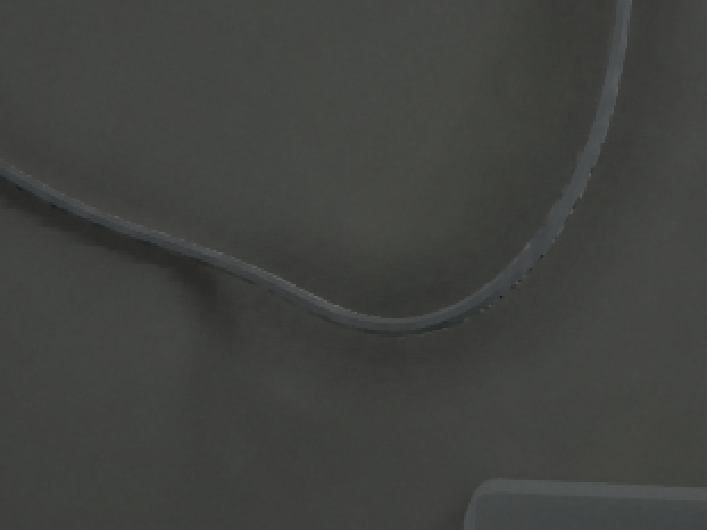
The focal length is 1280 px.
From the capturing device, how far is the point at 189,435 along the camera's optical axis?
6.27 inches

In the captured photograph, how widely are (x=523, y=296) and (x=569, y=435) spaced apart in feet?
0.058

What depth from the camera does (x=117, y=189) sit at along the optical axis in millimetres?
161

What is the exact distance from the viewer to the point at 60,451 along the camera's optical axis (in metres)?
0.161

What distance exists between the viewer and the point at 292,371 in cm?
15.8

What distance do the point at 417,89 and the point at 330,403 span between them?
0.130ft

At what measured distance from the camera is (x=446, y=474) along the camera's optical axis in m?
0.155

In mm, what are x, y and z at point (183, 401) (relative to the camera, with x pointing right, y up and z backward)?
(-20, -17, -160)

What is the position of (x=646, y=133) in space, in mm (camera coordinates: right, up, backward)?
(36, 16, -154)

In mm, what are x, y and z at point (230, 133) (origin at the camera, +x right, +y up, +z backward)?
(-15, 16, -160)

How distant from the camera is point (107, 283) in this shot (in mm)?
161

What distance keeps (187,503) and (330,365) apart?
24 mm

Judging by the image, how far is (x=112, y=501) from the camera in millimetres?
160

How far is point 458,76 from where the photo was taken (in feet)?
0.514

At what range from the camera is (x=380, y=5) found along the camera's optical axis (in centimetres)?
15.8
